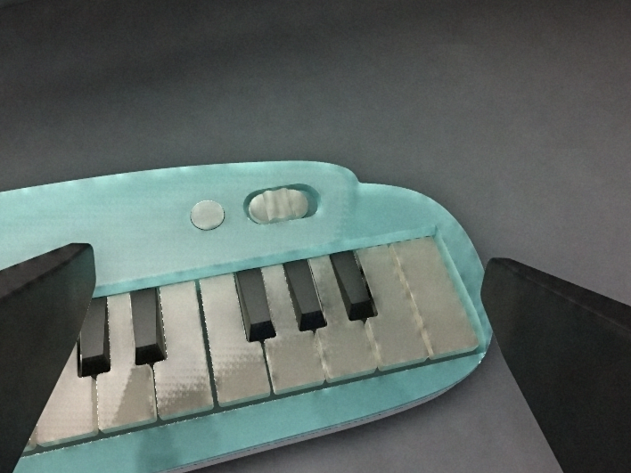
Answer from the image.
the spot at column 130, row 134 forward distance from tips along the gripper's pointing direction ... 10.6 cm
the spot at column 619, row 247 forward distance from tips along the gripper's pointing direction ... 6.5 cm
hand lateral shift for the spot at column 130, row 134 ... left: 6.1 cm
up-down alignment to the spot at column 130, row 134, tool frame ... up: 0.6 cm
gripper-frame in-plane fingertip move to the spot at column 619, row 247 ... right: 12.3 cm, down: 2.7 cm
